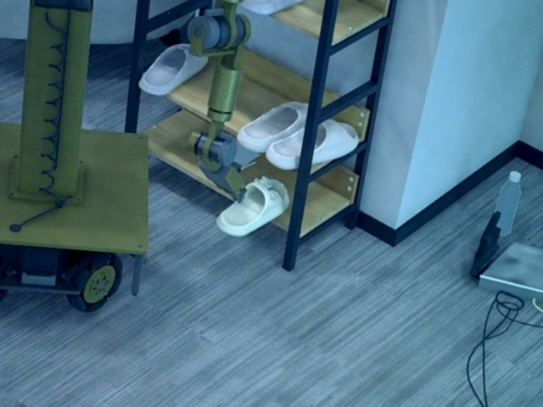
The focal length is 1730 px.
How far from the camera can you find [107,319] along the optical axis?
4.313 m

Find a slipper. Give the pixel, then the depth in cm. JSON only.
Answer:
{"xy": [265, 195], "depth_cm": 445.5}

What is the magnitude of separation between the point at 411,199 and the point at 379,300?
0.335 meters

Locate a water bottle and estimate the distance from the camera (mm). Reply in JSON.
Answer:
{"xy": [511, 196], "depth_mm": 4769}

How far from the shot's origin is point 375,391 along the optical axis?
13.901 ft

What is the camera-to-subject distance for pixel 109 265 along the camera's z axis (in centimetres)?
424.8

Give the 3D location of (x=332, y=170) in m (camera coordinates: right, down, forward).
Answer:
(0.164, -0.091, 4.695)

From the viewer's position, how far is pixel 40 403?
158.74 inches

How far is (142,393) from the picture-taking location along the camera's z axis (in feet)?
13.479

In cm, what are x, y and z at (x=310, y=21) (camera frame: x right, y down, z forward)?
(9.5, -44.9, 427.7)

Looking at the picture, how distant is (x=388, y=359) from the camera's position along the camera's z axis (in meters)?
4.344

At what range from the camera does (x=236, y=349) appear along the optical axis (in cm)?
428.9

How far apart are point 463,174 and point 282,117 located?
2.142 feet

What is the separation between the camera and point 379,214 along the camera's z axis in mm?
4727

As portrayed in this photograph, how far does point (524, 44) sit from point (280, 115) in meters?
0.774

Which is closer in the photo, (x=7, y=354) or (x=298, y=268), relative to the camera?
(x=7, y=354)

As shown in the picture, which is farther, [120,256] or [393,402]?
[120,256]

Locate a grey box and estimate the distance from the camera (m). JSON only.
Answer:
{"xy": [509, 276], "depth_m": 4.634}

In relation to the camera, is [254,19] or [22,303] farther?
[254,19]

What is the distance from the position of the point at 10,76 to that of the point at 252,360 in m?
1.387
